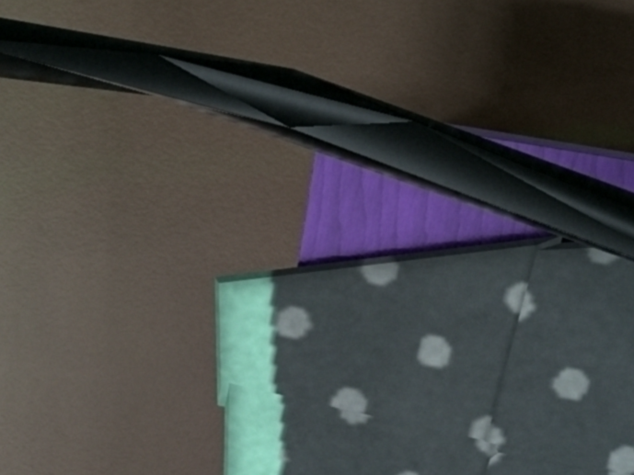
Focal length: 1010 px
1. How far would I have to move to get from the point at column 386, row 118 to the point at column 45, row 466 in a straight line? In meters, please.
0.327 meters
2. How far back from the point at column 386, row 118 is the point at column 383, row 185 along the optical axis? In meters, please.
0.168 meters
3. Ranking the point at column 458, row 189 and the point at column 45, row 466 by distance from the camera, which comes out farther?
The point at column 45, row 466
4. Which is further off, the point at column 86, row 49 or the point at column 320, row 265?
The point at column 320, row 265
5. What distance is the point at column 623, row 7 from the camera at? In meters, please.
0.334 meters
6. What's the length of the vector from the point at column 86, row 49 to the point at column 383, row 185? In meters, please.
0.174 meters
